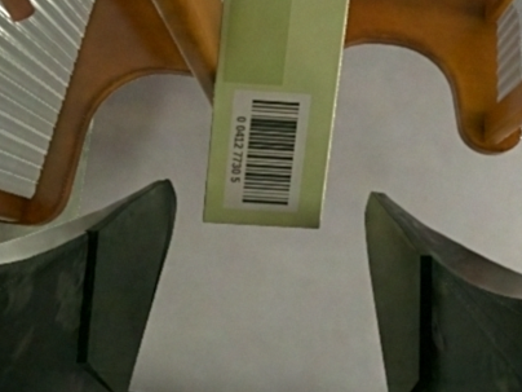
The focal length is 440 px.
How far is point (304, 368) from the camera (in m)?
0.358
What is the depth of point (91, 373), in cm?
9.4
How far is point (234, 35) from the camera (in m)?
0.120
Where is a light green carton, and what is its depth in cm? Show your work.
Pixel: (299, 56)
Edge pixels: (221, 22), (344, 33)
Span in the image = sqrt((344 - 221)**2 + (33 - 22)**2) = 123 px
True span ~ 3.4 cm
Depth = focal length * true span / span in the image = 440 * 3.4 / 123 = 12.2 cm
